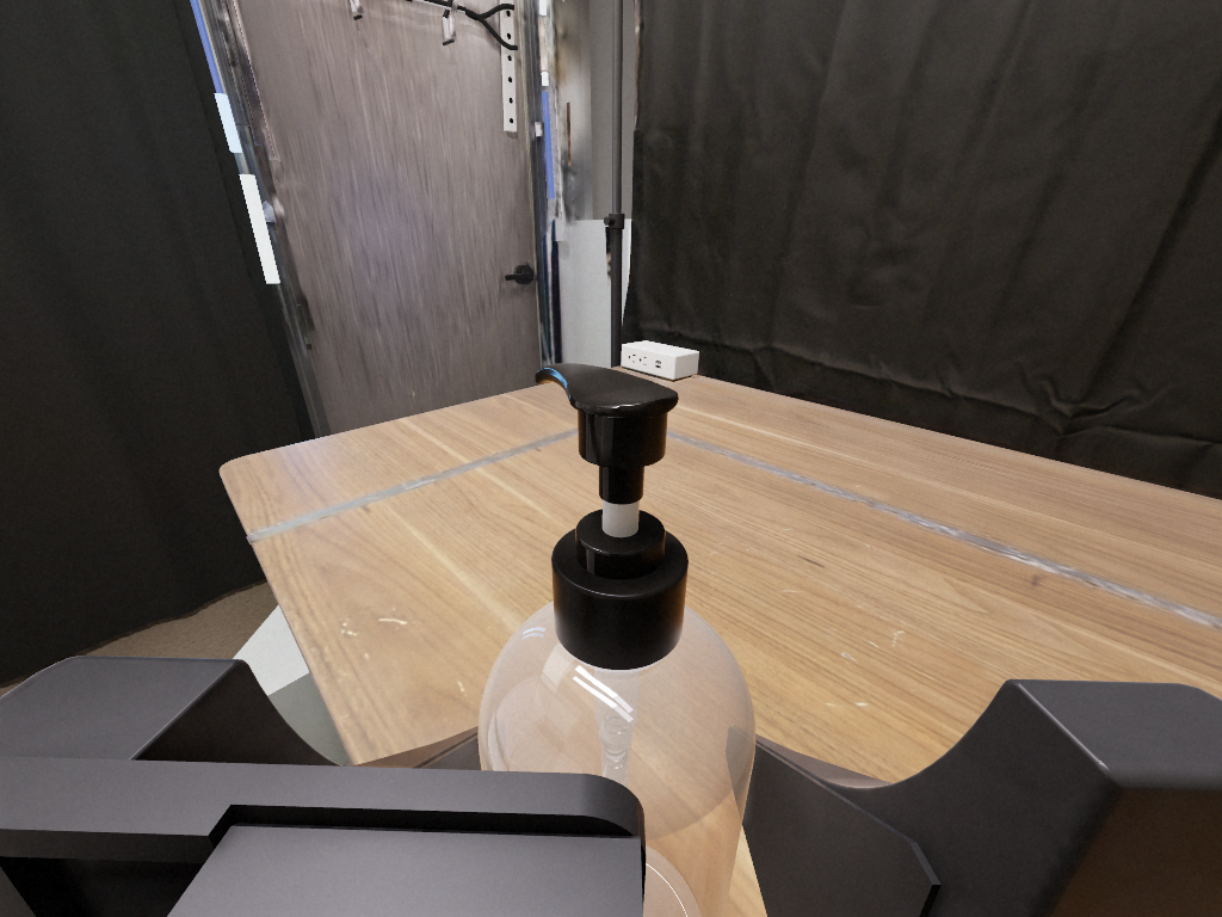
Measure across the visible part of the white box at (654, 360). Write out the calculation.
True size ~ 15.5 cm
Endpoints: (621, 353), (697, 369)
Size in pixels = sqrt((697 - 621)**2 + (369 - 353)**2) = 78 px
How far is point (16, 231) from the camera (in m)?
1.079
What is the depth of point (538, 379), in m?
0.114
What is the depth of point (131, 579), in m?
1.432
